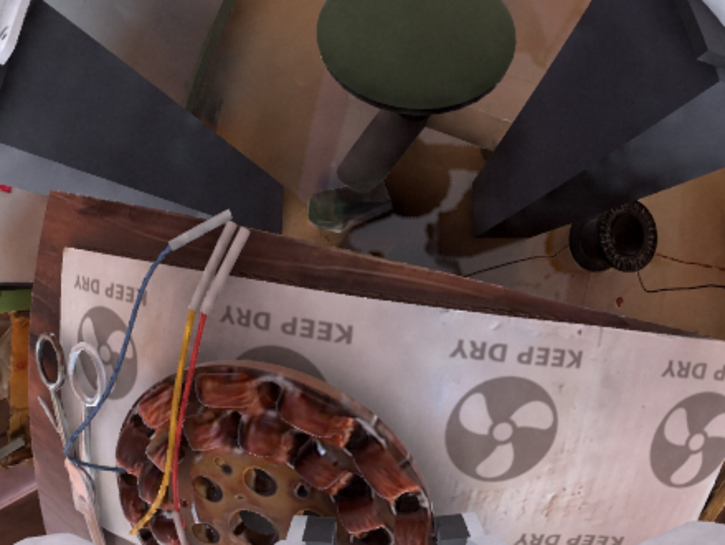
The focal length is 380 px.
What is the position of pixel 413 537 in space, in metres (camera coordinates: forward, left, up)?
(0.107, -0.017, -0.090)

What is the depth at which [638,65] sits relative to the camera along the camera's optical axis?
0.191 m

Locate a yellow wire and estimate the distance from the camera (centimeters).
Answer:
(227, 235), 12.0 centimeters

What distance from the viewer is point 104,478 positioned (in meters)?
0.142

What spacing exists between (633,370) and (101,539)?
10.52 inches

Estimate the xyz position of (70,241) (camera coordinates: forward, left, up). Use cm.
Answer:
(15.0, 14.5, 1.4)

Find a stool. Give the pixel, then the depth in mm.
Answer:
(398, 45), 459 mm

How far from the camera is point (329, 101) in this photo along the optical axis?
0.946m

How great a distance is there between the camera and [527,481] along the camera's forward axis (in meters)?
0.121

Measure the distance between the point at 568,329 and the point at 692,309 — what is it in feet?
3.753

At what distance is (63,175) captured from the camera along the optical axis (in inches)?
11.73

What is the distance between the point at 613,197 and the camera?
400 millimetres

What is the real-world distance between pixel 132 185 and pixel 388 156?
0.539 m

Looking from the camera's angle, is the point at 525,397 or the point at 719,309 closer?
the point at 525,397

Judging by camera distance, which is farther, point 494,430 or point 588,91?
point 588,91

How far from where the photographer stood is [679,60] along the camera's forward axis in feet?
0.479

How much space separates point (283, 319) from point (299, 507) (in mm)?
68

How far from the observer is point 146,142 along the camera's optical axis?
0.393 meters

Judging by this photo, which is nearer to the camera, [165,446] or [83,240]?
[165,446]
